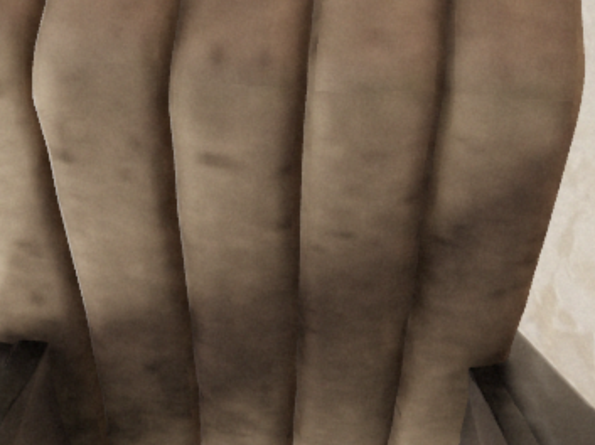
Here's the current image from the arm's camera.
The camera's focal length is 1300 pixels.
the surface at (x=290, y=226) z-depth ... 10.1 cm
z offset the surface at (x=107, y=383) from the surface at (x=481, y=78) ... 3.6 cm
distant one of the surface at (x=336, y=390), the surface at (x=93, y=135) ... the surface at (x=336, y=390)
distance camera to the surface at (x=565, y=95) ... 8.9 cm
